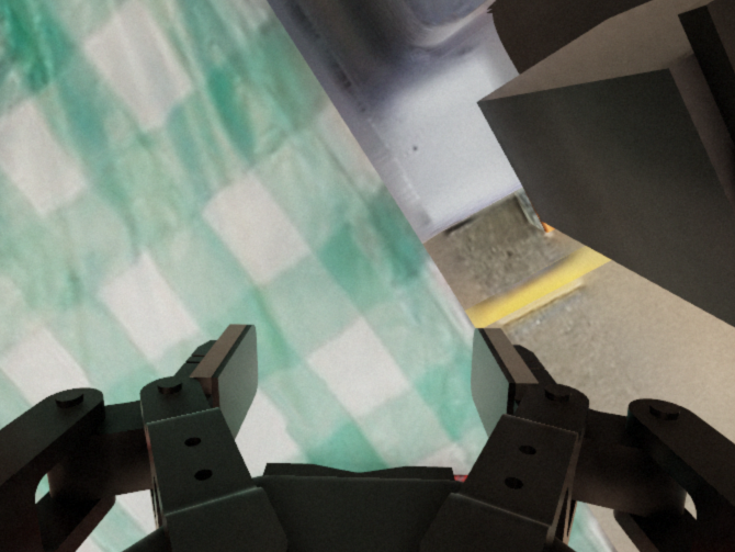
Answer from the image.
- What's the camera's distance to the spot at pixel column 185, row 314?
- 217 mm
- Could you estimate how far the spot at pixel column 142, row 402 is from the camera?
- 103 mm
- Can you measure the spot at pixel column 382, row 330 to the spot at pixel column 38, row 162?
- 149 mm
- Does the spot at pixel column 467, row 438 lie farther from the camera than the spot at pixel column 38, row 162?
- Yes
- In terms of depth, which comes first from the camera: the spot at pixel column 703, row 218 or the spot at pixel column 271, row 225?
- The spot at pixel column 271, row 225
